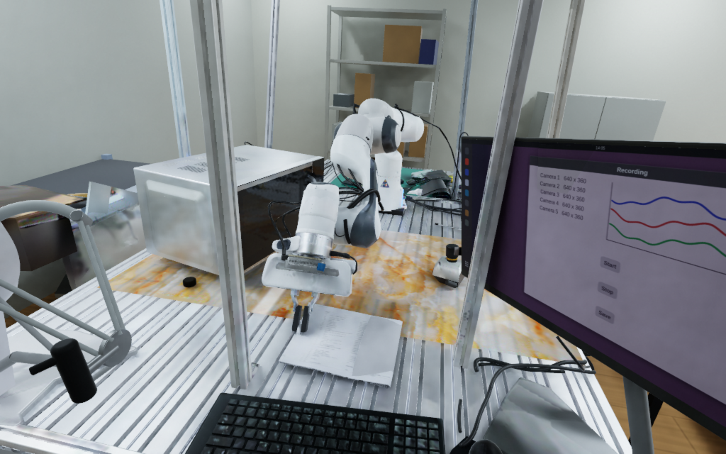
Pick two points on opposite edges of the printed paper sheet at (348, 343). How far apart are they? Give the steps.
Real span: about 21.7 cm
Edge pixels: (297, 331), (396, 355)
Span in the image = sqrt((396 - 297)^2 + (355 - 331)^2) = 102 px
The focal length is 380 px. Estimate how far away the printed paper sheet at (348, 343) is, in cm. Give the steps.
Distance = focal length * real span / span in the image = 380 * 21.7 / 102 = 80.8 cm
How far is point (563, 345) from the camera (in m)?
0.680
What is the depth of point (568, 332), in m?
0.550
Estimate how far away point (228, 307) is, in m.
0.620
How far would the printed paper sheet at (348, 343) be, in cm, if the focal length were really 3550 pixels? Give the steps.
Distance = focal length * real span / span in the image = 3550 * 21.7 / 102 = 755.2 cm
